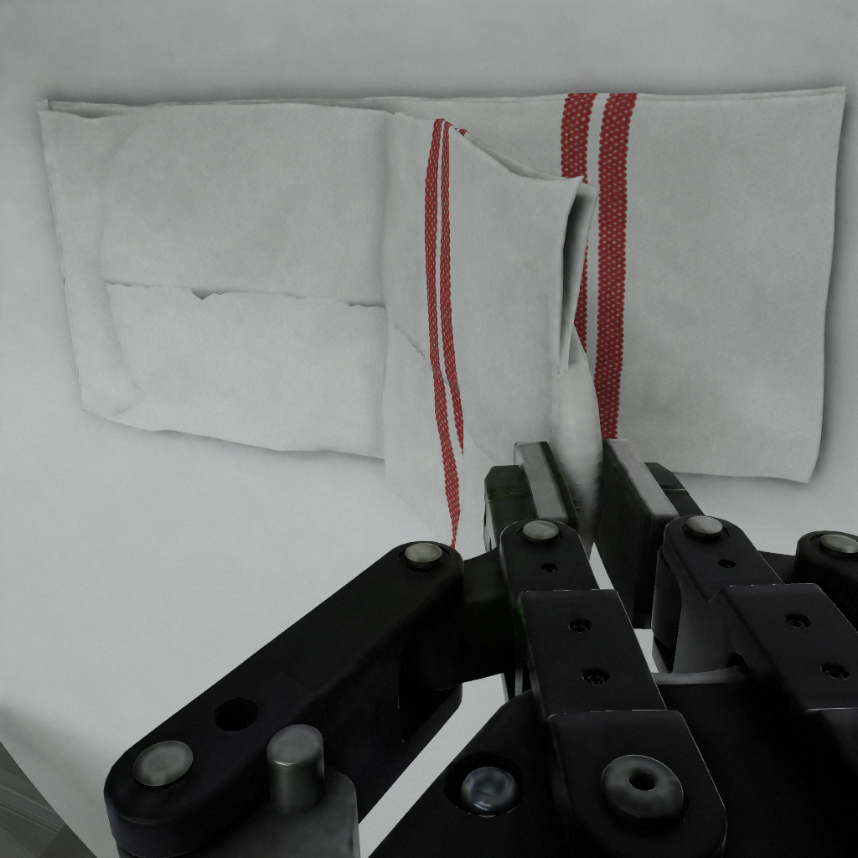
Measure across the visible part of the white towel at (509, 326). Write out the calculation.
True size ≈ 32.0 cm
Edges: (71, 333), (825, 321)
Size in the image = √((825 − 71)² + (333 − 321)²) = 754 px
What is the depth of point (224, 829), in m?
0.082
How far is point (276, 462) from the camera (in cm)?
38.5
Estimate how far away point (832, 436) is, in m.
0.305
